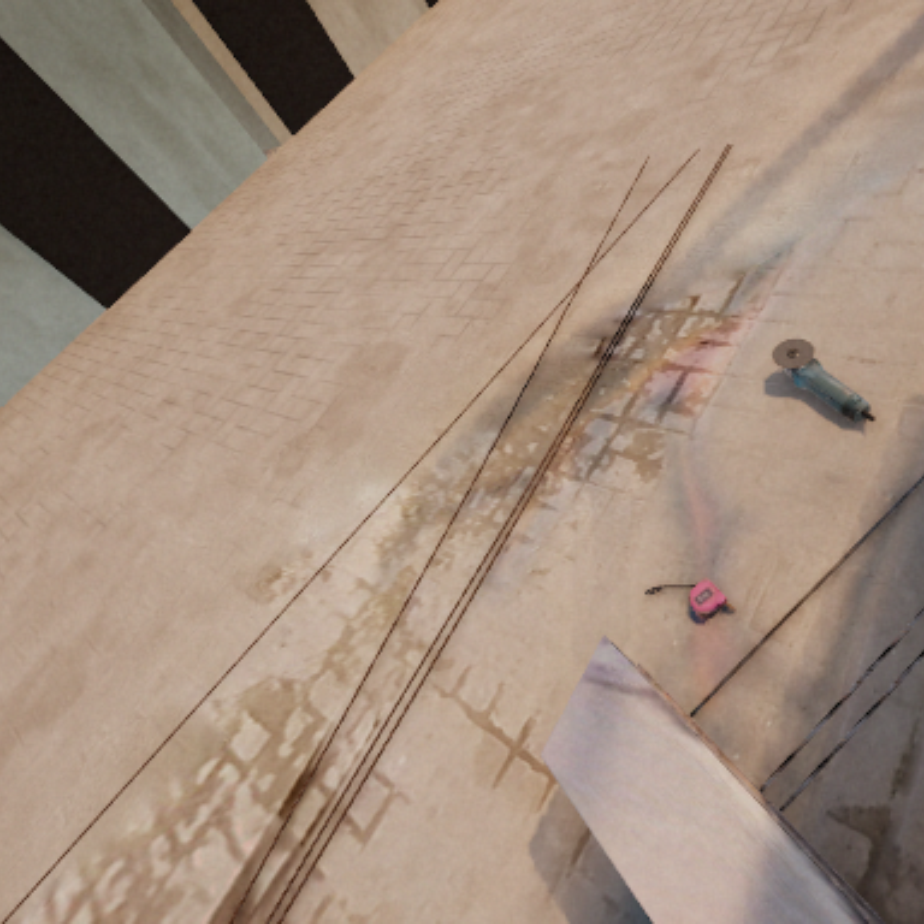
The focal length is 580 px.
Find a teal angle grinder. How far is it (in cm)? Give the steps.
Location: (840, 398)
Edges: (781, 341), (858, 422)
Apparent size = sqrt((858 - 781)**2 + (422 - 341)**2) = 112 px
Actual size ~ 27.9 cm
Depth = focal length * actual size / apparent size = 580 * 27.9 / 112 = 144.5 cm
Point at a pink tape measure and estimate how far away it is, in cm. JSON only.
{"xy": [701, 597], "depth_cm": 121.4}
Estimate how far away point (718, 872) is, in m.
0.715
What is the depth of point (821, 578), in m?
1.161
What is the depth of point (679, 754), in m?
0.809
